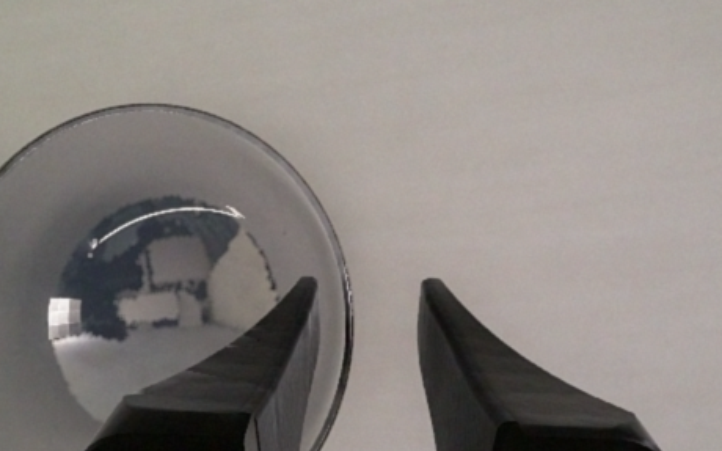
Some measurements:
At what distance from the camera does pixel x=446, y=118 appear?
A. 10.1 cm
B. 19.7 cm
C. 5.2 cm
B. 19.7 cm
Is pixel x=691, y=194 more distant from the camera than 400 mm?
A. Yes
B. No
B. No
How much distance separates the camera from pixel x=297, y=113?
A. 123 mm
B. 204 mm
B. 204 mm
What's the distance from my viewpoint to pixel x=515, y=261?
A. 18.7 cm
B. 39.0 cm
A. 18.7 cm
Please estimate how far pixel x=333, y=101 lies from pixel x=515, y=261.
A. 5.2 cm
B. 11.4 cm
B. 11.4 cm
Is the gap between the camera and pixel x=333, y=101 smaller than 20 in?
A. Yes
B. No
A. Yes
